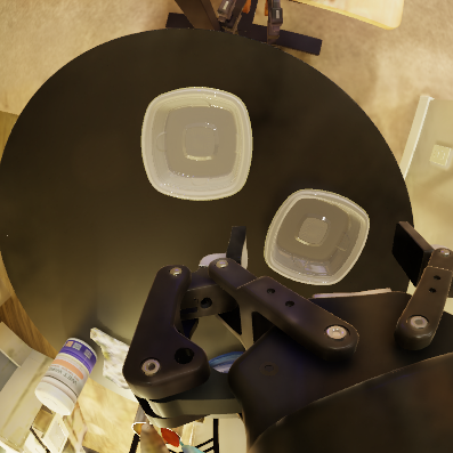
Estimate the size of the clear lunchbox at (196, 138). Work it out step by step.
Actual size ≈ 17.3 cm
Edges: (196, 88), (196, 200)
Apparent size = 200 − 88 = 112 px
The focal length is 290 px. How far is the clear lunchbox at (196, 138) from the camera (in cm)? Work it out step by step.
Depth = focal length × actual size ÷ apparent size = 290 × 17.3 ÷ 112 = 44.8 cm
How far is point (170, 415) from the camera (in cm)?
6.1
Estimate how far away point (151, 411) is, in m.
0.063
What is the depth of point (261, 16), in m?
1.086
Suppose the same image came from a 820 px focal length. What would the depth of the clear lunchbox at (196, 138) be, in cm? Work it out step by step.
Depth = focal length × actual size ÷ apparent size = 820 × 17.3 ÷ 112 = 126.7 cm
